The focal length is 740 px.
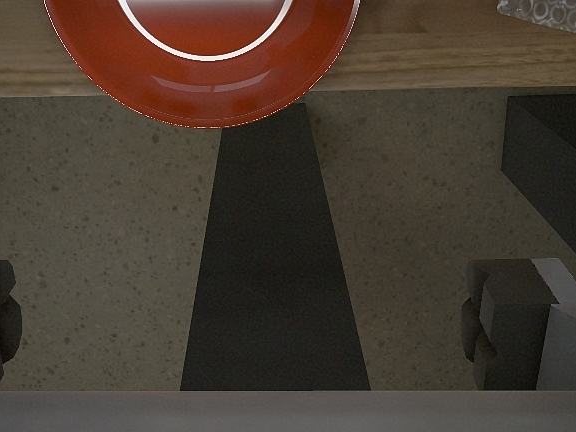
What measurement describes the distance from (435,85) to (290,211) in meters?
0.447

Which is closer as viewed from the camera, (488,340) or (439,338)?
(488,340)

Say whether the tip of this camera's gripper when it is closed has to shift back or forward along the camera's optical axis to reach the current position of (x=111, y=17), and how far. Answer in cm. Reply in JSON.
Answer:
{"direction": "forward", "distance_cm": 26.2}

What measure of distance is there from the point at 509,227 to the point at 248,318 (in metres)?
0.910

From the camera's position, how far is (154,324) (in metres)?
1.476

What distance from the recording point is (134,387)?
1533mm

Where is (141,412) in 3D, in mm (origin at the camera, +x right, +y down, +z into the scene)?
(-14, 19, 73)

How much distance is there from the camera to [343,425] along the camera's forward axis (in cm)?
7.1

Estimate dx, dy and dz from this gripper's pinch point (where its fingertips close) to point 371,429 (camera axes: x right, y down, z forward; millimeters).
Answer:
(16, 7, -60)

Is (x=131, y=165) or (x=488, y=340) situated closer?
(x=488, y=340)

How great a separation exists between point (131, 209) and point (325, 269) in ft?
2.427

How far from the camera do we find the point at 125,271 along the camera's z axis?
4.685 ft

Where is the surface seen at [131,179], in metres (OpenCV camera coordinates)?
(-0.286, -0.067, 1.356)

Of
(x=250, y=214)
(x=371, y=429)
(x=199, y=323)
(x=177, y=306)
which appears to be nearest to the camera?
(x=371, y=429)

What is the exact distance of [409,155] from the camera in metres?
1.357

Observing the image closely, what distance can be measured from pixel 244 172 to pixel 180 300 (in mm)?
548

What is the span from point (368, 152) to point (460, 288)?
1.132ft

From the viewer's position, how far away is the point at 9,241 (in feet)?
4.576

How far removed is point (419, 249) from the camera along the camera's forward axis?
1432 millimetres

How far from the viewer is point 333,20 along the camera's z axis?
388 mm

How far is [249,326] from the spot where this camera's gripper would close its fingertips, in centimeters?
50.2

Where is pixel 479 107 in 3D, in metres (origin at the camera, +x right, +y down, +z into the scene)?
(0.342, -0.194, 1.326)

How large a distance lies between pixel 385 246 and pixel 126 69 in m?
1.074

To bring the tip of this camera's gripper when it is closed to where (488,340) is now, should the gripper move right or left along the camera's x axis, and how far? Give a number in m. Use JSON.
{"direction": "right", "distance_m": 0.040}

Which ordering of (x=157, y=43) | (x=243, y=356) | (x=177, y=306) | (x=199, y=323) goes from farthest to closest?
(x=177, y=306), (x=199, y=323), (x=243, y=356), (x=157, y=43)

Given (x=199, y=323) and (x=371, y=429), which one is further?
(x=199, y=323)

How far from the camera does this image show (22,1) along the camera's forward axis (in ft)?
1.292
